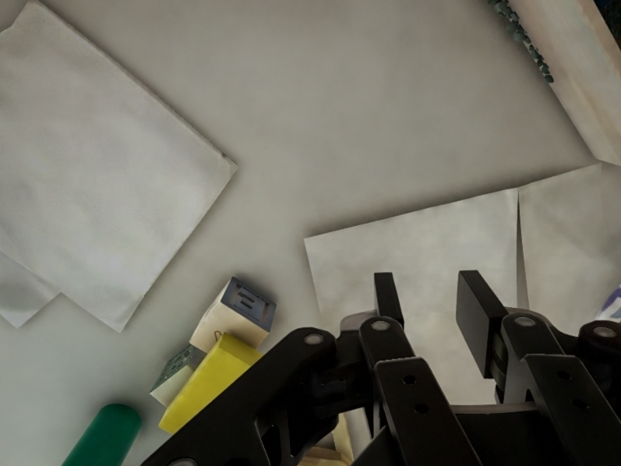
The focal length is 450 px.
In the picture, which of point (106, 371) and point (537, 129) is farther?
point (106, 371)

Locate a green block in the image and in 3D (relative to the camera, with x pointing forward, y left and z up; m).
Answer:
[109, 441], at (0.261, 0.114, -0.119)

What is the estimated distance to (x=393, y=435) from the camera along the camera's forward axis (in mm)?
83

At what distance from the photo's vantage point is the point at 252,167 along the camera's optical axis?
0.778ft

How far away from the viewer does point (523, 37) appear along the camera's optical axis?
20.2 cm

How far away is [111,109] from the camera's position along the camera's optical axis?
0.228 meters

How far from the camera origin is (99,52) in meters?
0.221

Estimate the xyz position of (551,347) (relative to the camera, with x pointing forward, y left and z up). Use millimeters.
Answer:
(107, -59, -28)

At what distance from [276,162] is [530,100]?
131 millimetres

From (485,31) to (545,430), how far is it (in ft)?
0.616

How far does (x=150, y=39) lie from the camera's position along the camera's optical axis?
8.66 inches

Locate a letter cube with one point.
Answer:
(238, 302)

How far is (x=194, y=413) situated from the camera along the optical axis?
0.764 ft

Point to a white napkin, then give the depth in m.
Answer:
(22, 166), 0.239 m

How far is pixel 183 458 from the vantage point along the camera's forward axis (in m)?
0.082

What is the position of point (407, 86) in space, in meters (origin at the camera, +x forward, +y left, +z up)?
(0.221, -0.048, 0.072)

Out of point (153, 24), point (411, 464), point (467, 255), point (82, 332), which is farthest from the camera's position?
point (82, 332)

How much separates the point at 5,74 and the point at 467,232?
240 mm

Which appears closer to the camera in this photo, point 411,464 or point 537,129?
point 411,464
